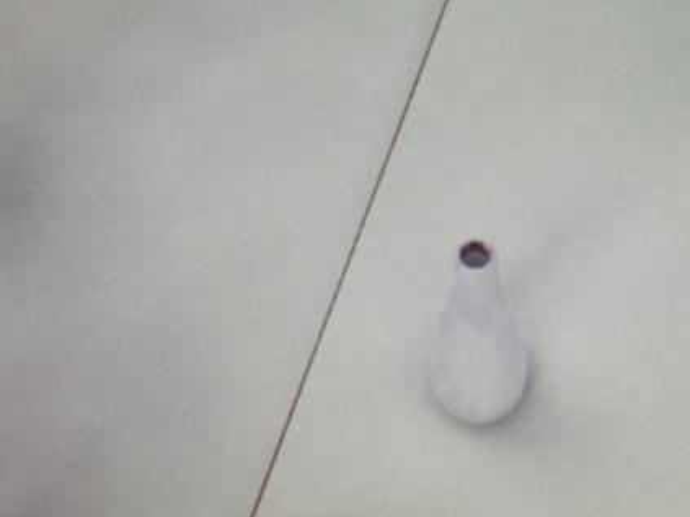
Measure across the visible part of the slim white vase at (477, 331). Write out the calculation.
Physical size ~ 4.1 cm
Opposite edges: (435, 331), (520, 331)
Size in pixels = 520 - 435 = 85 px
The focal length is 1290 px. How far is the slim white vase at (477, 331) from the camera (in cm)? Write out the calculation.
Depth = focal length * physical size / size in pixels = 1290 * 4.1 / 85 = 62.2 cm
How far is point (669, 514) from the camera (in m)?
0.648
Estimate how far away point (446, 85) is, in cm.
78.5
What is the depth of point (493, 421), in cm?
67.2
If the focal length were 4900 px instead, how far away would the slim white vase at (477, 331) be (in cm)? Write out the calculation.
Depth = focal length * physical size / size in pixels = 4900 * 4.1 / 85 = 236.4 cm
